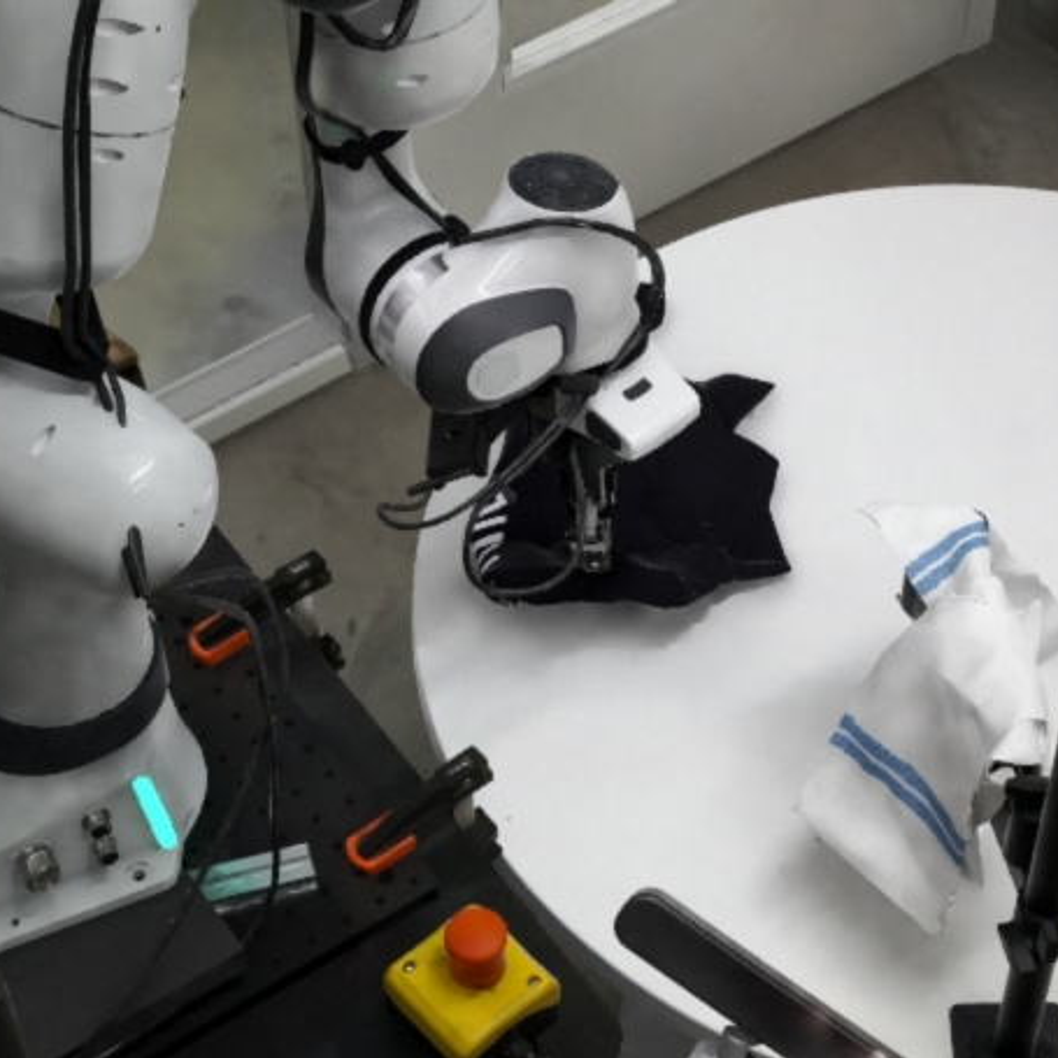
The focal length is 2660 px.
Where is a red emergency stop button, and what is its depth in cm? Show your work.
Location: (484, 956)
Opposite edges: (475, 906), (475, 989)
Span in the image = 989 − 906 = 83 px
True span ≈ 5.0 cm
Depth = focal length × true span ÷ span in the image = 2660 × 5.0 ÷ 83 = 160.2 cm
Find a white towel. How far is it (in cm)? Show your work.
Location: (982, 624)
Opposite edges: (898, 904), (979, 516)
Span in the image = √((979 − 898)² + (904 − 516)²) = 396 px
True span ≈ 25.6 cm
Depth = focal length × true span ÷ span in the image = 2660 × 25.6 ÷ 396 = 172.0 cm
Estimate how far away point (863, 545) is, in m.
2.039
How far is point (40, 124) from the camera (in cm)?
129.1
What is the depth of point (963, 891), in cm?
183.7
